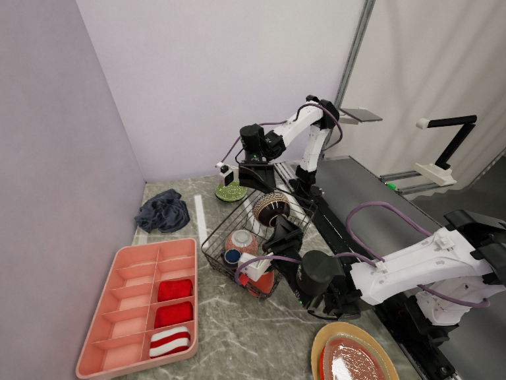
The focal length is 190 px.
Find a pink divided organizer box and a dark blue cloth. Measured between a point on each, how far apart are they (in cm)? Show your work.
Pink divided organizer box: pixel (112, 320), depth ≈ 50.9 cm
Dark blue cloth: pixel (155, 210), depth ≈ 76.4 cm
Gap in the image plane ≈ 26.1 cm
Depth gap = 76.4 − 50.9 = 25.5 cm
Total distance = √(gap in the image plane² + depth gap²) = √(26.1² + 25.5²) = 36.5 cm
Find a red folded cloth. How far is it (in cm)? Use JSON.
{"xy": [184, 310], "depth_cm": 50.4}
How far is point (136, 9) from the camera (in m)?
0.63
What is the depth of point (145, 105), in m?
0.81
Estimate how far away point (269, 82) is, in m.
0.90
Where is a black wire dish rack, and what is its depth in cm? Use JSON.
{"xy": [259, 290], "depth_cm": 49.6}
